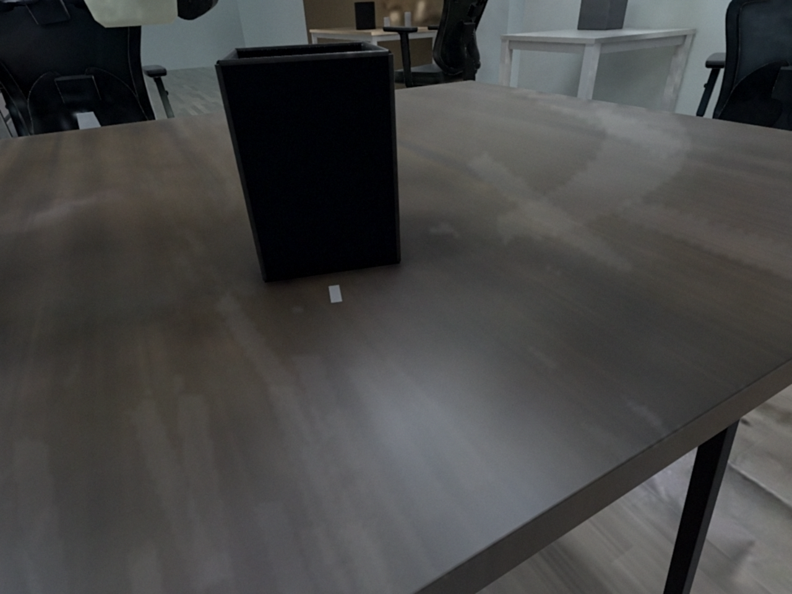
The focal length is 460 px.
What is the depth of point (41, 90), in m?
1.552
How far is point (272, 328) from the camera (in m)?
0.239
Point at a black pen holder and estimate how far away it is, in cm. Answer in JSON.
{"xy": [297, 186], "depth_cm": 25.3}
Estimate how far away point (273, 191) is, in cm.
25.2
